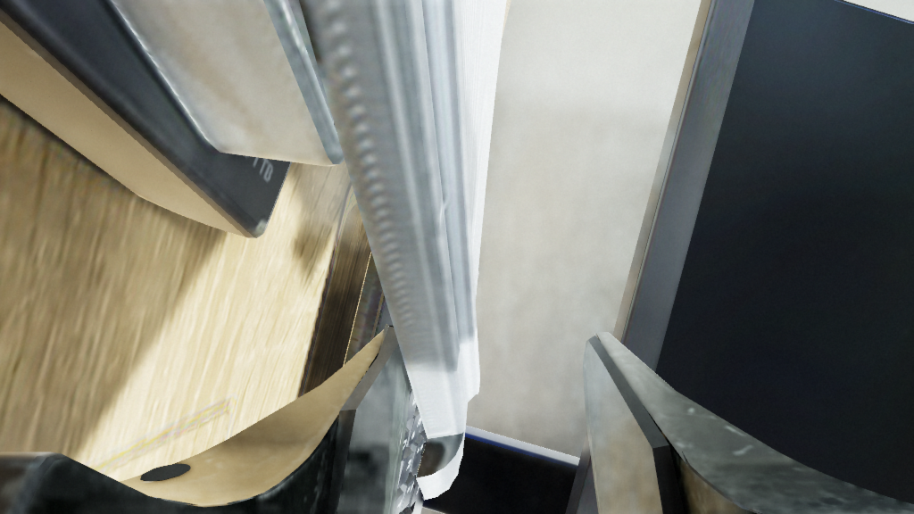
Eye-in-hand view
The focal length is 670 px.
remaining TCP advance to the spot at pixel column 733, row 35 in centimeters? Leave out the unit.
16.5
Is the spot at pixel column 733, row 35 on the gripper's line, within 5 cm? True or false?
False.
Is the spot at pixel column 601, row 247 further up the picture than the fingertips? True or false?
True.
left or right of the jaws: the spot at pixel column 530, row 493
right
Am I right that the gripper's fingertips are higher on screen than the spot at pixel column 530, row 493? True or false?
True.
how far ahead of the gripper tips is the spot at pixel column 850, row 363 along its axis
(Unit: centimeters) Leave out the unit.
7.3
